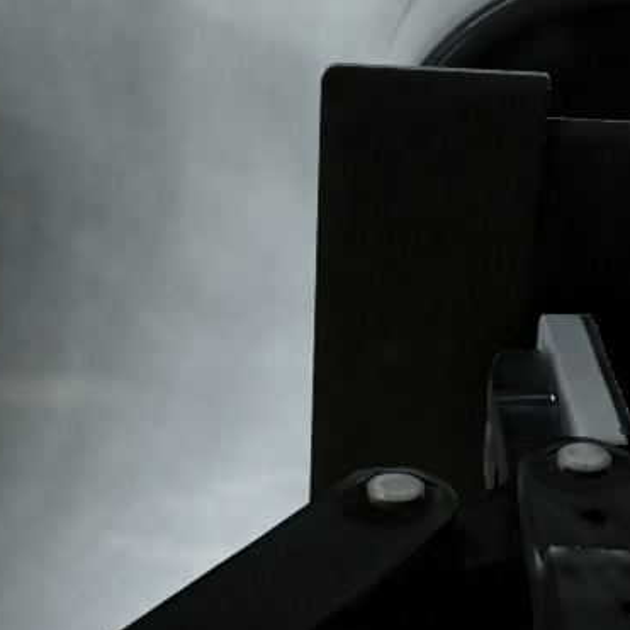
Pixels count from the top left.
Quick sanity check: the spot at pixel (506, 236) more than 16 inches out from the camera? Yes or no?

No

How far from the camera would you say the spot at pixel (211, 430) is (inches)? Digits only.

13.4

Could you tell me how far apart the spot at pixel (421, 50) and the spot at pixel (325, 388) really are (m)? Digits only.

0.069

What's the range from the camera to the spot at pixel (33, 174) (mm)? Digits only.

318

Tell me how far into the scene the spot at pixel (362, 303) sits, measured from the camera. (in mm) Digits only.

169

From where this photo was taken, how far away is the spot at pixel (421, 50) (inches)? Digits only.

8.4

